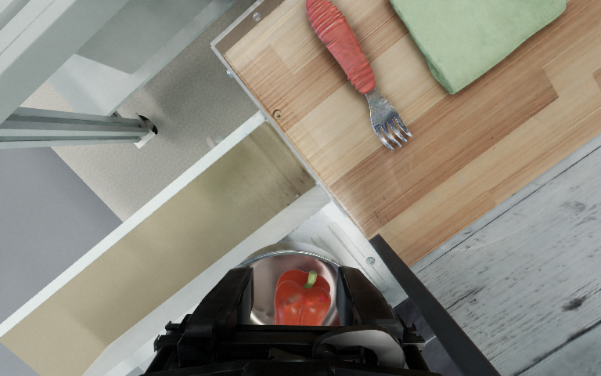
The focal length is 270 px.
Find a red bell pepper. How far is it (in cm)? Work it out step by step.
Location: (311, 303)
Edge pixels: (274, 297), (330, 298)
Size in pixels = √((330 − 274)² + (298 − 297)²) = 56 px
Physical size ≈ 4.0 cm
Distance from the camera = focal length × physical size ÷ size in pixels = 270 × 4.0 ÷ 56 = 19.3 cm
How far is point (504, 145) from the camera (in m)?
0.231
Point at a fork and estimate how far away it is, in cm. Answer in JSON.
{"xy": [354, 63], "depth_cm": 20.2}
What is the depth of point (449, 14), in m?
0.202
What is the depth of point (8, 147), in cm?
34.7
